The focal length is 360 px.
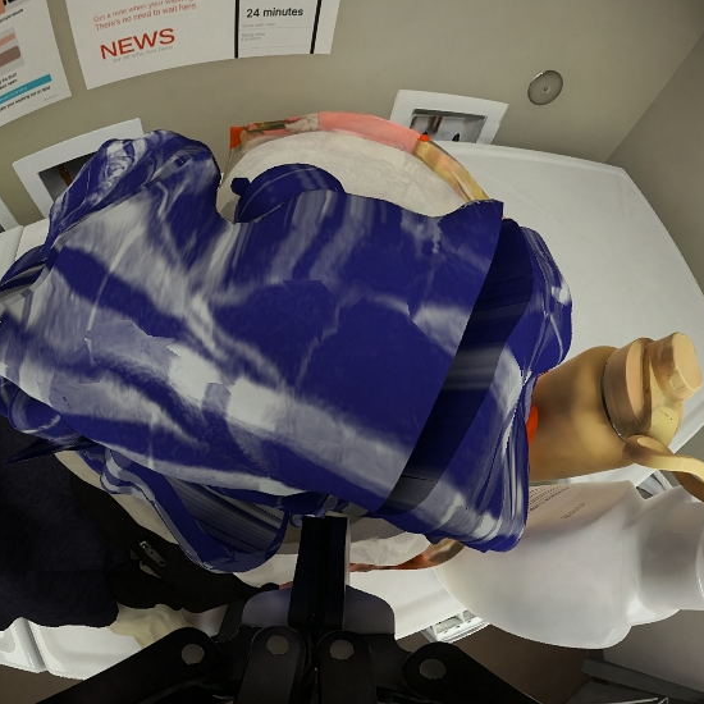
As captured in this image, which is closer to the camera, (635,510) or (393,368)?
(393,368)

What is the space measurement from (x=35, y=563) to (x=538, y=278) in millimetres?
330

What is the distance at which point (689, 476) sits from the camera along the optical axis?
0.428 ft

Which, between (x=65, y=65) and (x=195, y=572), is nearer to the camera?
(x=195, y=572)

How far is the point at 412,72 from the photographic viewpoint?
527 millimetres

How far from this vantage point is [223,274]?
0.241ft

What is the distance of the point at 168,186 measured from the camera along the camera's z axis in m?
0.088

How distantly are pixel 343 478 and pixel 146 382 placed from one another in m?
0.044

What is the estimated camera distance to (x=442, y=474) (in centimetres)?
6.7

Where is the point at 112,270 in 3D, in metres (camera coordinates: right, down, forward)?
(-0.052, -0.017, 0.065)

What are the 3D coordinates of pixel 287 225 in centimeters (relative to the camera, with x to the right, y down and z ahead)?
(-1.6, -3.1, 8.3)

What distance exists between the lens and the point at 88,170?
11.7cm

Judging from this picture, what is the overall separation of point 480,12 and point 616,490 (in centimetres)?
73.0

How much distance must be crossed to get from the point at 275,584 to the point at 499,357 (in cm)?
23.2

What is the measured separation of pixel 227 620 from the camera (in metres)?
0.255

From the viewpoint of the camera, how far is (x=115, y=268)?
0.066 m

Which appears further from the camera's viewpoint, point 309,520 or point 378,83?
point 378,83

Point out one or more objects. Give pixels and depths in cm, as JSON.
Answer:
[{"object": "yellow bottle", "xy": [608, 428], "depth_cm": 18.2}]
